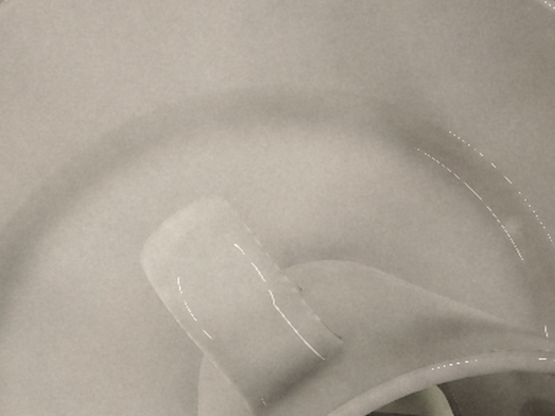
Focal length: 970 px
How far does the camera sit from the spot at pixel x=350, y=48?
=> 248 millimetres
Is the spot at pixel x=77, y=214 in excess of 100 millimetres from the lens? Write 1 for yes and 0 for no.
=> 1
Work out how far the spot at pixel x=49, y=153 is from the camera's viewpoint.
=> 242 millimetres
Could you work out the distance between the spot at pixel x=350, y=48 and the spot at pixel x=518, y=26?
=> 42 millimetres
